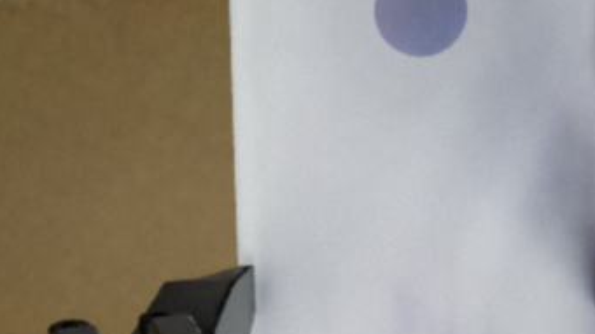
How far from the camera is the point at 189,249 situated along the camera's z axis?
1.269ft

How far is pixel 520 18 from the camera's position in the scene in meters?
0.220

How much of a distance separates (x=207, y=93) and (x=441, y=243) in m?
0.170

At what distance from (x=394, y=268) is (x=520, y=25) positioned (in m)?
0.055

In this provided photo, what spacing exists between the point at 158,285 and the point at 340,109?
180mm

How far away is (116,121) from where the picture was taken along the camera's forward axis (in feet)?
1.264

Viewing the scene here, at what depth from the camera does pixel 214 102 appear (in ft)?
1.254

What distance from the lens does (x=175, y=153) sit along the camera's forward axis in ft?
1.261

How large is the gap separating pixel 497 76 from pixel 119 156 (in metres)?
0.193

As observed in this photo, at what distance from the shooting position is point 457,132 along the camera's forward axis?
224 millimetres

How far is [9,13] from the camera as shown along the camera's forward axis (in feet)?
1.268

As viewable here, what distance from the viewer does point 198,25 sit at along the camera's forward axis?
14.98 inches

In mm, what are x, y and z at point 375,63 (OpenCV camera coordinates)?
(16, -21, 224)

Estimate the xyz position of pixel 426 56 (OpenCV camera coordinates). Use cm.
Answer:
(2.6, -2.2, 22.3)

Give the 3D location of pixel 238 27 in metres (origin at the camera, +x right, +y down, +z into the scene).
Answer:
(-0.012, -0.028, 0.225)

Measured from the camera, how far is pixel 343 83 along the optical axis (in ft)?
0.738
